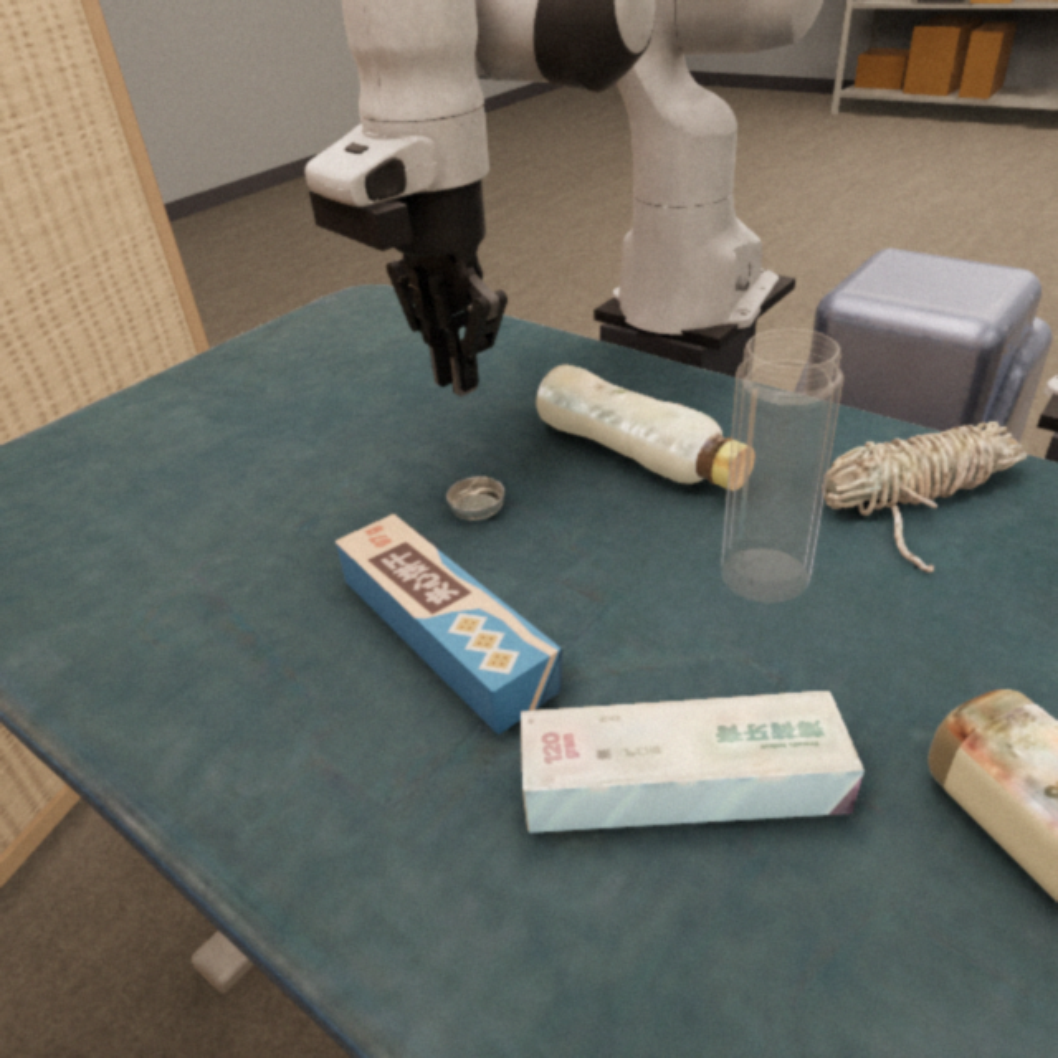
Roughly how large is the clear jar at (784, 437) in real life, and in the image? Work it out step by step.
Actual span ≈ 19.8 cm
Opposite edges: (771, 603), (793, 327)
Span in the image = sqrt((793 - 771)^2 + (603 - 327)^2) = 277 px
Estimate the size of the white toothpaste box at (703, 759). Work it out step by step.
Actual span ≈ 18.7 cm
Opposite edges: (522, 770), (856, 751)
Span in the image = sqrt((856 - 522)^2 + (770 - 751)^2) = 335 px
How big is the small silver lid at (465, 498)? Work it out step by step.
Actual span ≈ 5.0 cm
Opposite edges: (446, 498), (502, 498)
Span in the image = 502 - 446 = 56 px
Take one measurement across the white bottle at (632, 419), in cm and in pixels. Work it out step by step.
Actual span ≈ 5.5 cm
Opposite edges: (620, 452), (642, 395)
Span in the image = sqrt((642 - 620)^2 + (452 - 395)^2) = 61 px
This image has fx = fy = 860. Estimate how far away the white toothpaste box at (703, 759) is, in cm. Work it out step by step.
Distance = focal length * actual span / span in the image = 860 * 18.7 / 335 = 48.0 cm
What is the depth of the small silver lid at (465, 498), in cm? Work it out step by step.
Distance = focal length * actual span / span in the image = 860 * 5.0 / 56 = 76.8 cm
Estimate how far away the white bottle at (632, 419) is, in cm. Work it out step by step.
Distance = focal length * actual span / span in the image = 860 * 5.5 / 61 = 77.5 cm
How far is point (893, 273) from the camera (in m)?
1.036
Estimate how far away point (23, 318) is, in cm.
115.5
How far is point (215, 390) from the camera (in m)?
0.983
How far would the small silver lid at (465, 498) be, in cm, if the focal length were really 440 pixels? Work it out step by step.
Distance = focal length * actual span / span in the image = 440 * 5.0 / 56 = 39.3 cm
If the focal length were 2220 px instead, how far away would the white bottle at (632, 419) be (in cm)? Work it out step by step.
Distance = focal length * actual span / span in the image = 2220 * 5.5 / 61 = 200.2 cm
